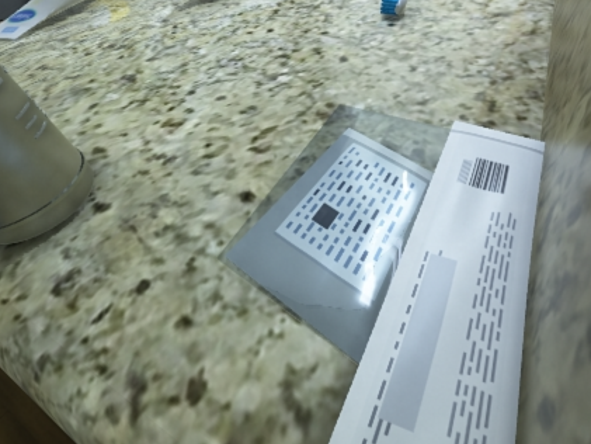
**Identify the one closer to the camera: pixel 462,382 or pixel 84,72.**
Pixel 462,382.

**Identify the one closer to the camera: the toothbrush located at 390,3 or pixel 482,96.**
Pixel 482,96.

**Identify the one closer to the camera: pixel 62,413 or pixel 419,23.**
Pixel 62,413.

**Identify the one closer to the camera: pixel 572,246 or the translucent bag located at 331,274.**
Pixel 572,246.

